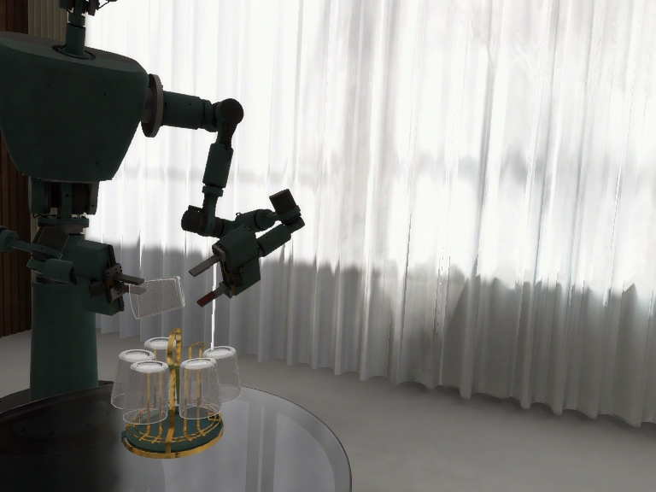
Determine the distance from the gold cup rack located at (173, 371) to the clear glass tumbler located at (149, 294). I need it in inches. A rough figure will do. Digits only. 6
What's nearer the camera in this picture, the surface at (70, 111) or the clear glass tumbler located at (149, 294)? clear glass tumbler located at (149, 294)
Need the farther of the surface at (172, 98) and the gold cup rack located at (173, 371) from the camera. surface at (172, 98)
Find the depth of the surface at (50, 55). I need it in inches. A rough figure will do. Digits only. 41
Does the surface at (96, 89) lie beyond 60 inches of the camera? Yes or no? No
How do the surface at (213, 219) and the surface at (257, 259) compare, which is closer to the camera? surface at (257, 259)
